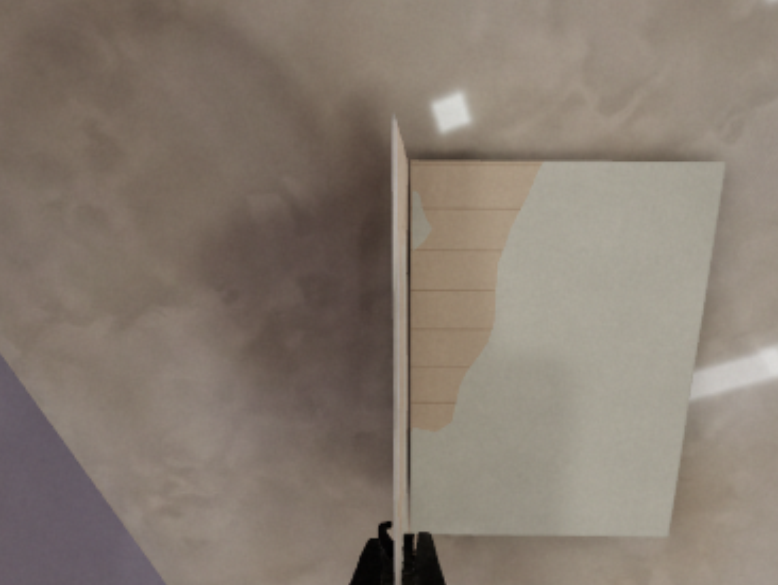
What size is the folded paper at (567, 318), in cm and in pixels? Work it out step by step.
Actual size: about 12.9 cm
Edges: (566, 535), (568, 162)
Size in pixels = sqrt((568 - 566)^2 + (535 - 162)^2) = 373 px
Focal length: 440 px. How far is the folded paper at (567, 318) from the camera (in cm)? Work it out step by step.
Depth = focal length * actual size / size in pixels = 440 * 12.9 / 373 = 15.2 cm
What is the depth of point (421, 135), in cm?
13.3
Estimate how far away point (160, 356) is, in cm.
15.9
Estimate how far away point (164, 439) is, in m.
0.171
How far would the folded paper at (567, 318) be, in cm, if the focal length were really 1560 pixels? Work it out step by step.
Depth = focal length * actual size / size in pixels = 1560 * 12.9 / 373 = 54.0 cm
